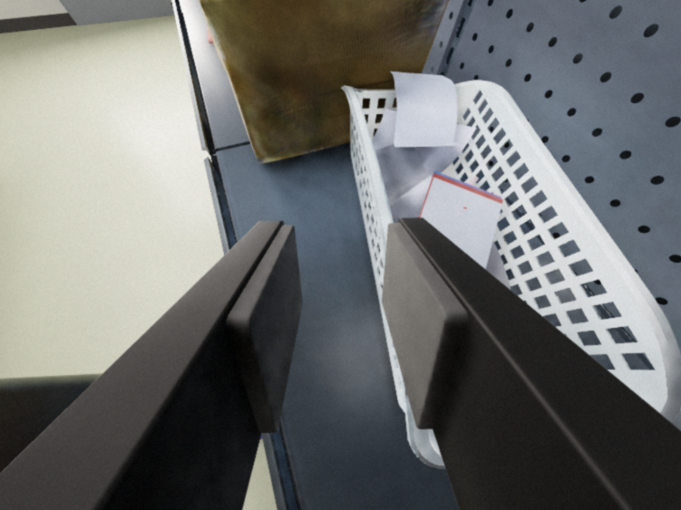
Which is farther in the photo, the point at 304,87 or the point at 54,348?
the point at 54,348

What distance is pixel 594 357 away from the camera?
0.598 feet

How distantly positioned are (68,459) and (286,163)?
0.26m

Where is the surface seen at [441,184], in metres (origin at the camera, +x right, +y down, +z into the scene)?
(0.074, -0.052, 0.171)

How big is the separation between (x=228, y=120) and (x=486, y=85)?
0.27 m

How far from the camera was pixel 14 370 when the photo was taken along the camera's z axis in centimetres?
103.4

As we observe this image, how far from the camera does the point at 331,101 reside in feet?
0.69

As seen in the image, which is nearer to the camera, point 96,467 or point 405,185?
point 96,467

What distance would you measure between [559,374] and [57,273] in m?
1.98

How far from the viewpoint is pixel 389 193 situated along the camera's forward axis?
0.698 ft

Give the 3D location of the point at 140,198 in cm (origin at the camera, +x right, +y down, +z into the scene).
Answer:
(-129.7, -36.3, 146.1)

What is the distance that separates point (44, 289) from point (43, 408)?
5.056ft

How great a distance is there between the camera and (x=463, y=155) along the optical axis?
216 millimetres

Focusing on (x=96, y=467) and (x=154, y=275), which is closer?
(x=96, y=467)

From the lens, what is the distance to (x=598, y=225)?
0.416ft

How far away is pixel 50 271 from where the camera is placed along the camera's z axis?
1233 millimetres

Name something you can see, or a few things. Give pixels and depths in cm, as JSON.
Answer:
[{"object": "white plastic basket", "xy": [569, 212], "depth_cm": 13.6}, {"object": "white paper", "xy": [416, 92], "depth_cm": 20.2}]

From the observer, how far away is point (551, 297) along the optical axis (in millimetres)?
148
